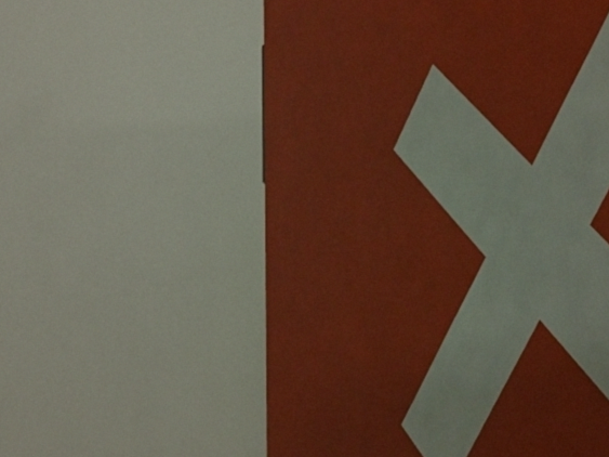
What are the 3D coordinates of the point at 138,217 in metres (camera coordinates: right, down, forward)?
(-0.040, -0.003, 0.368)

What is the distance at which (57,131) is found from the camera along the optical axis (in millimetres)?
377

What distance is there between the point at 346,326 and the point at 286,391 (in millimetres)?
19

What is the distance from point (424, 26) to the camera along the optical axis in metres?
0.216

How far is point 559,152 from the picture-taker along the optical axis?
7.39 inches

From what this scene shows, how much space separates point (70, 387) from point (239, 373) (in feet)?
0.132

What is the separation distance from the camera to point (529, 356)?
18.8 centimetres

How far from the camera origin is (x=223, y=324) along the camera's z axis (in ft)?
1.178

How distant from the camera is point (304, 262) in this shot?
0.236 metres

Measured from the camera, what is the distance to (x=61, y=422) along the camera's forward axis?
35.9 cm

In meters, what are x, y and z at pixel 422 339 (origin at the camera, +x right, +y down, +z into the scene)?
(0.016, 0.015, 0.207)

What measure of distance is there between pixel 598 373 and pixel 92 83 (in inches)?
8.88

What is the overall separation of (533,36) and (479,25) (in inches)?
0.47

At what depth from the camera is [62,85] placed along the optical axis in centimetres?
38.0

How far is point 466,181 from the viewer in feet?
0.666

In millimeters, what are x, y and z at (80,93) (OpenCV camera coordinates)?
(-55, -33, 378)
